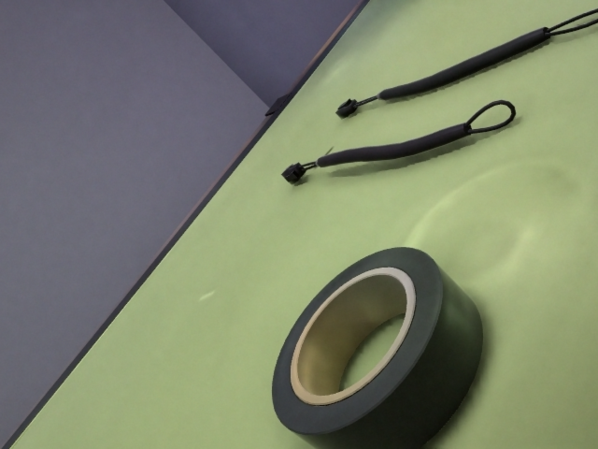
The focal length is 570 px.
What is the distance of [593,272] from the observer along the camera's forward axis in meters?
0.13

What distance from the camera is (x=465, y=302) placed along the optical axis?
5.51 inches

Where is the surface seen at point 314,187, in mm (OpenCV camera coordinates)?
(8, -19, 296)

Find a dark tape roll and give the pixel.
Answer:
(448, 357)

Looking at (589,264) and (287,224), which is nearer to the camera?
(589,264)

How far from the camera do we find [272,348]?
0.21m

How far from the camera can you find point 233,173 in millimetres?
453

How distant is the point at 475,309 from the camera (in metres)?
0.14

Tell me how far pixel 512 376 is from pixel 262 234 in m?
0.20

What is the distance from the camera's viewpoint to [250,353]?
0.22 meters

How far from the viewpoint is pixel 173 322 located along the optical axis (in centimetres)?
31.3

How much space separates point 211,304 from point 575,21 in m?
0.20

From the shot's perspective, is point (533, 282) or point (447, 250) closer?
point (533, 282)

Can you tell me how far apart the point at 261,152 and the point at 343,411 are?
0.32 meters

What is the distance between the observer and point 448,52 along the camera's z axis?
0.29 meters

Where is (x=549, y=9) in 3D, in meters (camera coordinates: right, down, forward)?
(0.105, -0.090, 0.236)

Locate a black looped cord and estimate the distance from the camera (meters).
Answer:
(366, 152), 0.247 meters

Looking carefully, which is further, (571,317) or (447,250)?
(447,250)
